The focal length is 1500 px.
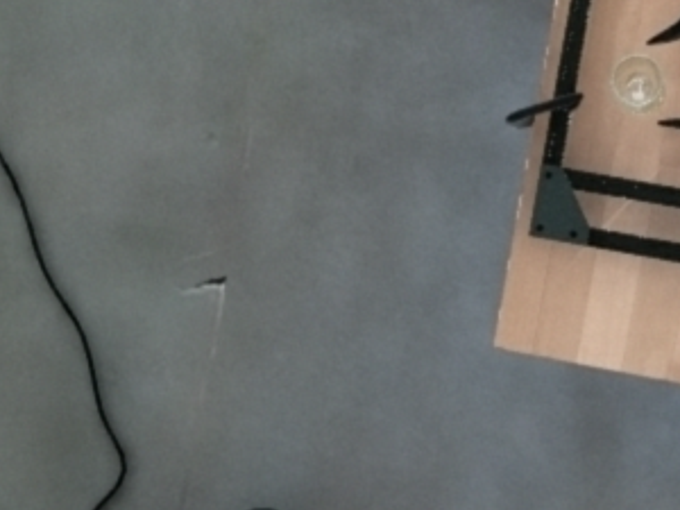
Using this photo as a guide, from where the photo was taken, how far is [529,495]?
90.08 inches

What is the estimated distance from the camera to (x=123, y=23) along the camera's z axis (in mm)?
2424

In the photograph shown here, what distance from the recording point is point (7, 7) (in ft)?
8.096

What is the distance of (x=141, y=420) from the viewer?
7.966ft

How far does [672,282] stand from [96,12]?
1.247 m

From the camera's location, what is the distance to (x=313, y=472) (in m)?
2.365

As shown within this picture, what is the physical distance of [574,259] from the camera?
4.997ft

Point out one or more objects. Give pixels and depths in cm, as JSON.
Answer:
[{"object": "transparent vase", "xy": [642, 91], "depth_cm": 149.6}]

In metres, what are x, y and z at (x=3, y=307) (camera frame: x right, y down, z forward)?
(-0.531, 0.083, 2.478)

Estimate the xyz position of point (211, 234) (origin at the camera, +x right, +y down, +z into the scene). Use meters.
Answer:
(-0.198, -0.032, 2.397)

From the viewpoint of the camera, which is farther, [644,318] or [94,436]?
[94,436]

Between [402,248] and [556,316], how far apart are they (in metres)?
0.812

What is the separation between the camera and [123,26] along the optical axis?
2.424 meters

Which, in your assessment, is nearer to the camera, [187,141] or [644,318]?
[644,318]

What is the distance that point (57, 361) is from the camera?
245.8cm

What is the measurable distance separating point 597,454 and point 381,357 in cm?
36.5

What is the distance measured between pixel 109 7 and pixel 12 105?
0.222 metres
